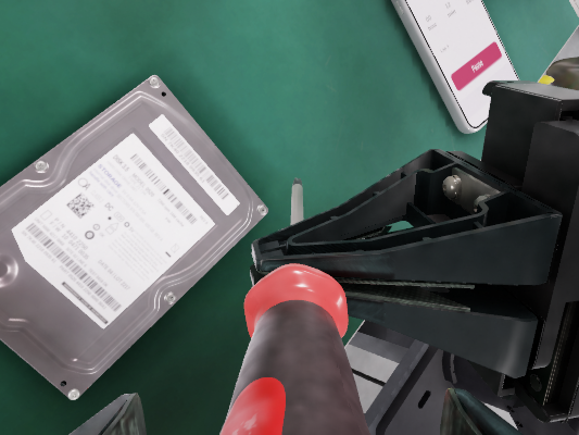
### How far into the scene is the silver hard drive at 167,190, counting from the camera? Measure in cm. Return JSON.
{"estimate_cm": 27.0}

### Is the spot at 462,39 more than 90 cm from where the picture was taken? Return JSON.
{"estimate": false}

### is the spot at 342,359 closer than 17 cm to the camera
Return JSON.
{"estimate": true}

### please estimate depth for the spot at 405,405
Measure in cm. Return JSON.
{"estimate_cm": 35.3}

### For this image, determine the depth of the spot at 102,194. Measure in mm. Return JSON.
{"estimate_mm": 256}

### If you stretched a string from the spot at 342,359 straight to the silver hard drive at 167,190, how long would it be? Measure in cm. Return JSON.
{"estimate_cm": 19.5}

